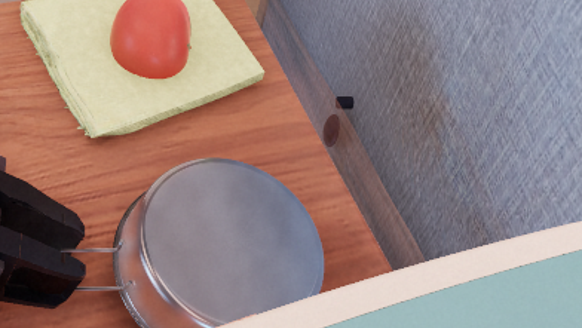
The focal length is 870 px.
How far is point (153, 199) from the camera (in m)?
0.383
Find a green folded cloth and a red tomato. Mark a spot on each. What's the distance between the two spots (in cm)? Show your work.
Green folded cloth: at (73, 40), depth ~ 48.2 cm
Red tomato: at (149, 31), depth ~ 46.5 cm
Offset in the image plane ~ 4.4 cm
Depth offset = 48.2 - 46.5 = 1.7 cm
Straight-line distance = sqrt(offset in the image plane**2 + depth offset**2) = sqrt(4.4**2 + 1.7**2) = 4.7 cm
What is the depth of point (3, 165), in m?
0.396
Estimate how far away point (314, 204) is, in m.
0.456
